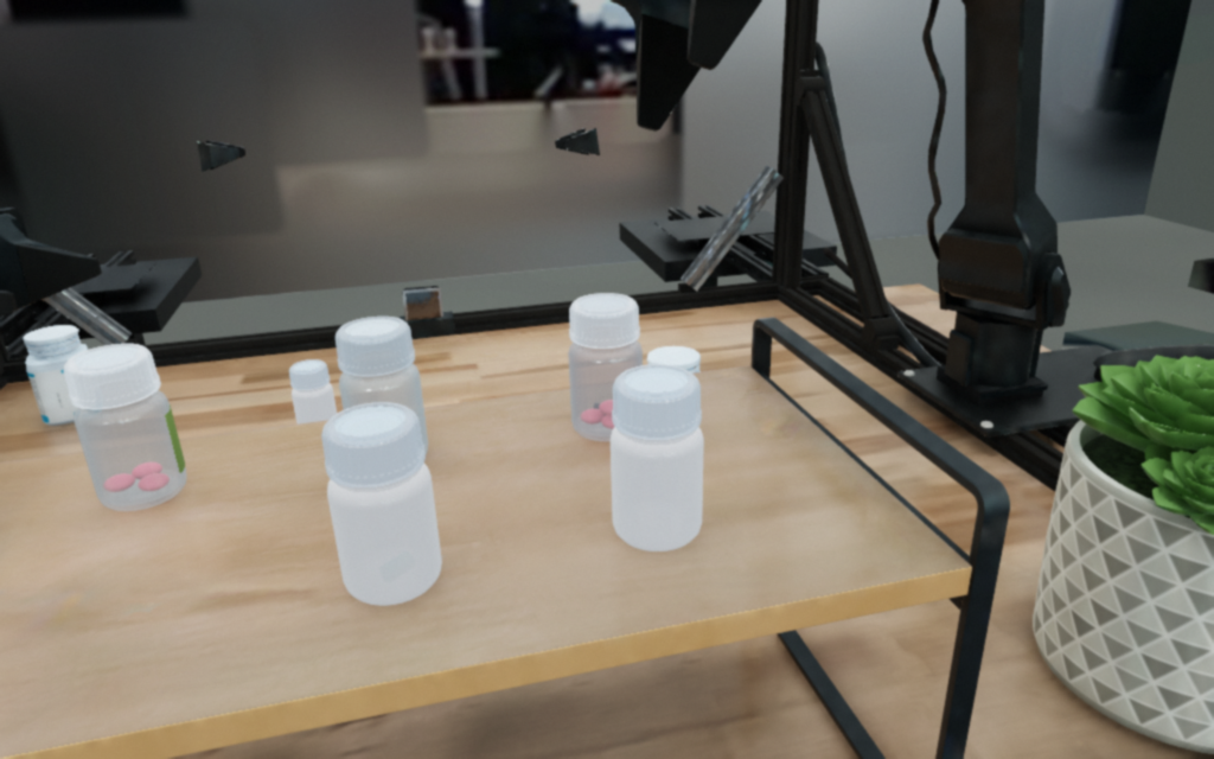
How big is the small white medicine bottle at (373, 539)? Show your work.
Actual size ≈ 3.3 cm
Opposite edges: (336, 546), (437, 528)
Size in pixels = √((437 - 336)² + (546 - 528)²) = 103 px
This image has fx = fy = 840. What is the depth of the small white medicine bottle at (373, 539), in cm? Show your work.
Depth = focal length · actual size / size in pixels = 840 · 3.3 / 103 = 26.9 cm
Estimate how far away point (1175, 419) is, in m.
0.396
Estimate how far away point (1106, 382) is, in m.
0.437
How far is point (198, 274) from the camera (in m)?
1.313
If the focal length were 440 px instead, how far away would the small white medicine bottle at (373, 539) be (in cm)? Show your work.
Depth = focal length · actual size / size in pixels = 440 · 3.3 / 103 = 14.1 cm
